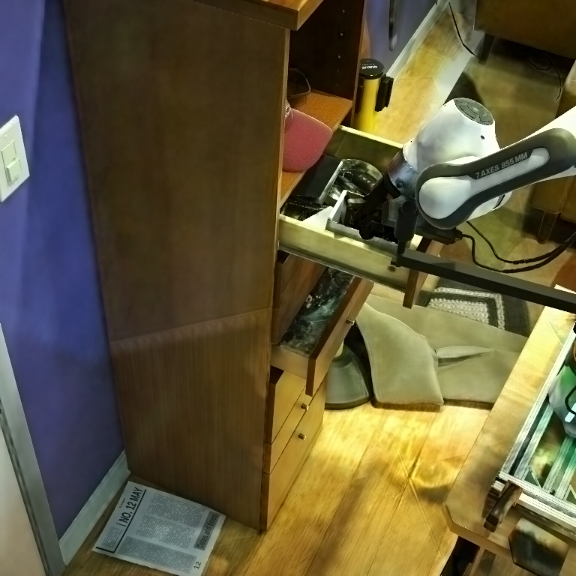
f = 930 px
the newspaper page near column 173, row 541 camera range:
2.34m
depth reading for the spot at pixel column 505, row 555:
1.59m
the spot at pixel column 535, row 349 depth (from camera):
1.88m
estimated depth of the drawer near column 299, row 448:
2.41m
the spot at pixel column 213, row 385 z-depth:
2.03m
